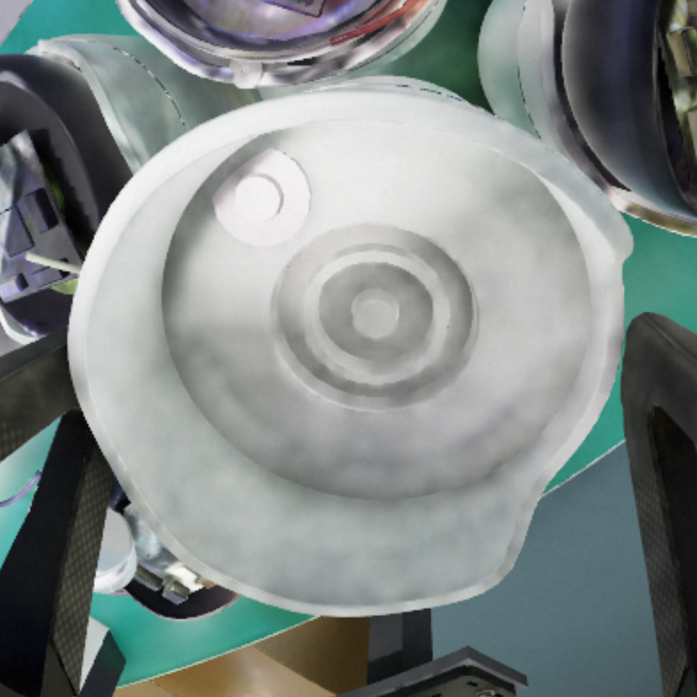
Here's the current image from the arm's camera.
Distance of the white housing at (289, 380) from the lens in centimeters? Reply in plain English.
10.8 cm.

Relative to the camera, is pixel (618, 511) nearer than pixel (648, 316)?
Nope.

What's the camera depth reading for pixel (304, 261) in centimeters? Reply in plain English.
Looks like 10.2 cm.

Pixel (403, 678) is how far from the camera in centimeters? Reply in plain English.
It's about 41.5 cm away.

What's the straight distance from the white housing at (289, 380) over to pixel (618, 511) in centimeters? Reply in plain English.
Estimated: 144.6 cm.

